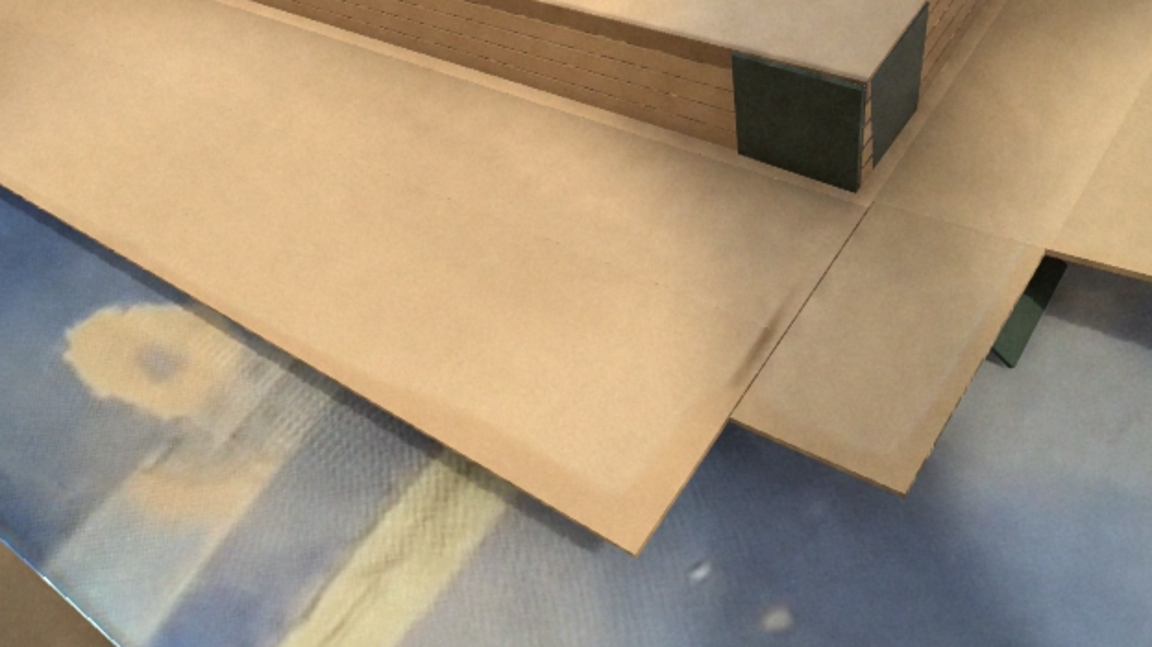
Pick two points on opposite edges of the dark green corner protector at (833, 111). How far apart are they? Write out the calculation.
Physical size ≈ 5.9 cm
Opposite edges: (736, 137), (918, 90)
Size in pixels = √((918 - 736)² + (137 - 90)²) = 188 px
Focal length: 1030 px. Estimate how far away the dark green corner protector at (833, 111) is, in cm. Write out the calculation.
Depth = focal length · physical size / size in pixels = 1030 · 5.9 / 188 = 32.3 cm
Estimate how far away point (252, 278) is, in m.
0.389
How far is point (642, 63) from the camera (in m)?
0.357
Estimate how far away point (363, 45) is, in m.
0.459
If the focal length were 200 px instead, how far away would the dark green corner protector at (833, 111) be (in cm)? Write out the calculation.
Depth = focal length · physical size / size in pixels = 200 · 5.9 / 188 = 6.3 cm
